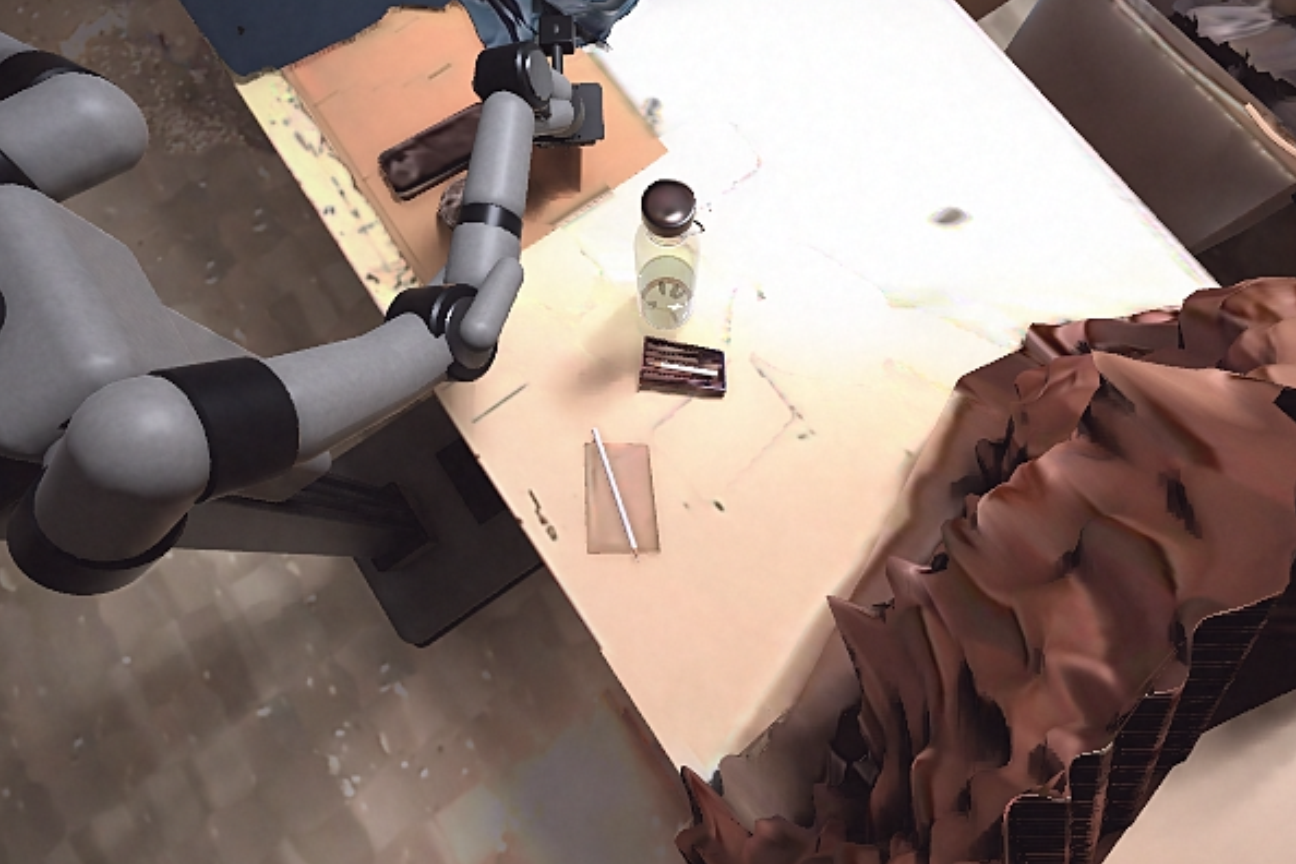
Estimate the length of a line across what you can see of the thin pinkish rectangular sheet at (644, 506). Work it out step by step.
Actual span ≈ 14.3 cm
Endpoints: (624, 443), (659, 551)
Span in pixels = sqrt((659 - 624)^2 + (551 - 443)^2) = 114 px
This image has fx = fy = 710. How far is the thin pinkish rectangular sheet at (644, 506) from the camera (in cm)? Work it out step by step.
Depth = focal length * actual span / span in pixels = 710 * 14.3 / 114 = 89.1 cm
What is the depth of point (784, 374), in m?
0.912
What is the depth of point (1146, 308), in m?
0.910
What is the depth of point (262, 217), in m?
1.988
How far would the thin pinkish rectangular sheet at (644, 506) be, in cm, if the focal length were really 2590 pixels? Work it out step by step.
Depth = focal length * actual span / span in pixels = 2590 * 14.3 / 114 = 324.9 cm
